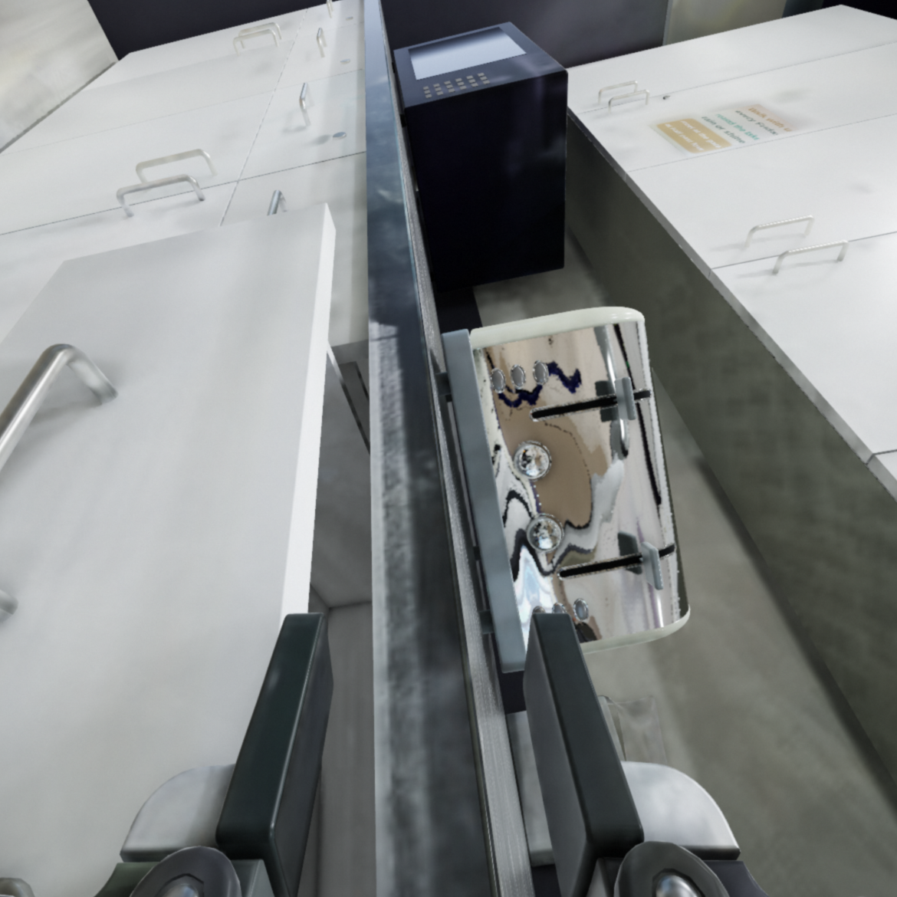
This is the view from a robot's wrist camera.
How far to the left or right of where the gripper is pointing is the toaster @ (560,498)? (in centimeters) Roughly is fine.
10 centimeters right
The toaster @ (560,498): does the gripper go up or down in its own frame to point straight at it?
down
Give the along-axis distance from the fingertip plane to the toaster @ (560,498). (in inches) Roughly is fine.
10 inches
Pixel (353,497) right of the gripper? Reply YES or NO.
NO
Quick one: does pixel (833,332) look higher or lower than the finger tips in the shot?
higher
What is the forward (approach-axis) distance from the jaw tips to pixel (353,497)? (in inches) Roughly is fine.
13 inches
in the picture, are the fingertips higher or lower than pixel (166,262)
lower
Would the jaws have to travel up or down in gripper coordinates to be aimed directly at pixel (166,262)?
up
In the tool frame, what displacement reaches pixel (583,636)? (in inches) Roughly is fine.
5 inches right, 9 inches down, 8 inches forward
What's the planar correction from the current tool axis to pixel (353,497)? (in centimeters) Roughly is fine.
7 centimeters left, 18 centimeters down
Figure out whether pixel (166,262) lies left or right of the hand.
left
